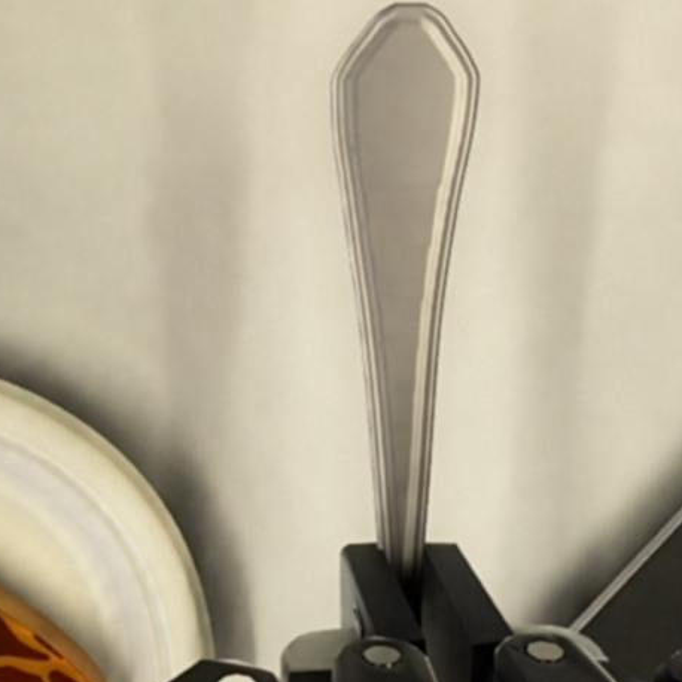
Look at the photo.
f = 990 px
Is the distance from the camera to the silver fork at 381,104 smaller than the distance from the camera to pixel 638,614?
Yes.

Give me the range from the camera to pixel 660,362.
Approx. 236 millimeters.

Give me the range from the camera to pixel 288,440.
Approx. 227 millimeters.

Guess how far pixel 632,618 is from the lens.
Approx. 233 millimeters.

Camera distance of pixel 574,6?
Approx. 217 millimeters.

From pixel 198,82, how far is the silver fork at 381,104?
Approx. 69 millimeters.

